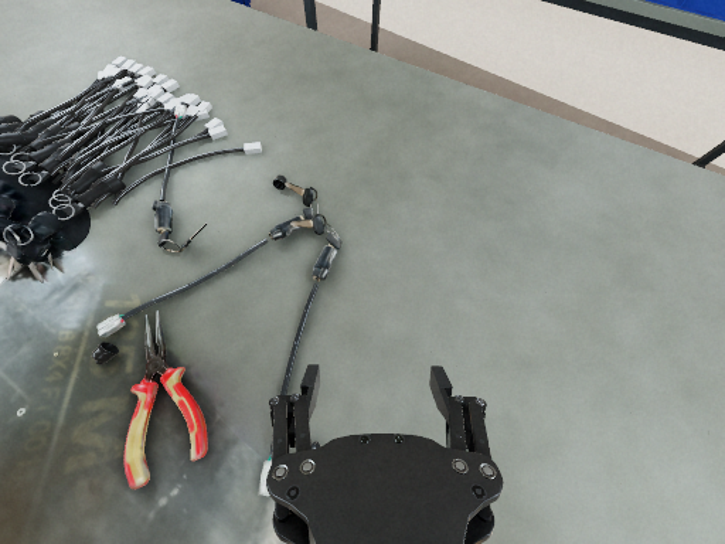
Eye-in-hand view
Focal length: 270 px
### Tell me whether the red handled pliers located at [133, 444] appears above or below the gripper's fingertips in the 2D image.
In the 2D image, the red handled pliers located at [133, 444] is below the gripper's fingertips.

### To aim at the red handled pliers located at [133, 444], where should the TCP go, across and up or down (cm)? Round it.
Move the gripper 23 centimetres left and 12 centimetres down.

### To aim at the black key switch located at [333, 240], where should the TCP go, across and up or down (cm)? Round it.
Move the gripper 5 centimetres left and 4 centimetres up.

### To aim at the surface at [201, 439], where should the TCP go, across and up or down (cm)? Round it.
Move the gripper 16 centimetres left and 12 centimetres down.

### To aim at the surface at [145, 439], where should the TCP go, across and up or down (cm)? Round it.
Move the gripper 23 centimetres left and 13 centimetres down.

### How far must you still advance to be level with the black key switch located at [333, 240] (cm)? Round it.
About 22 centimetres, forward only.

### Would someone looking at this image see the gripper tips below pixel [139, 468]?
No.

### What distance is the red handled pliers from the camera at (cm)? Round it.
It's roughly 26 centimetres from the lens.

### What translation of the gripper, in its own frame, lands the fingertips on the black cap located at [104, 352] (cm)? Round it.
The TCP reaches the black cap located at [104, 352] after a tool-frame translation of 29 centimetres left, 5 centimetres down and 11 centimetres forward.

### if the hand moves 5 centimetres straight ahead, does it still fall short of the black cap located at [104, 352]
Yes.

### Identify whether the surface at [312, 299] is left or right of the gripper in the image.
From what I can see, left.

